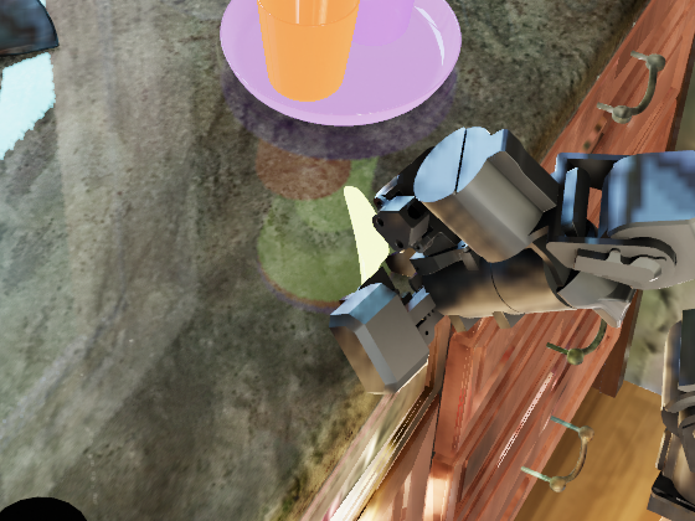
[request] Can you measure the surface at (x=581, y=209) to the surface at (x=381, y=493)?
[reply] 1.4 feet
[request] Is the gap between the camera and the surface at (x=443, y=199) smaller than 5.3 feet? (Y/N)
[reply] Y
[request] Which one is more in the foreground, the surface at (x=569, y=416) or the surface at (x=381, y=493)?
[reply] the surface at (x=381, y=493)
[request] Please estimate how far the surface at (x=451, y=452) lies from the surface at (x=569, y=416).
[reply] 1.8 feet
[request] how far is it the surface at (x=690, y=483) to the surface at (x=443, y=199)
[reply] 1.0 feet
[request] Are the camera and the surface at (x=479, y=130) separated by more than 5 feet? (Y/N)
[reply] N
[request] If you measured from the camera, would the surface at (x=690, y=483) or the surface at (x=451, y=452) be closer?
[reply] the surface at (x=690, y=483)
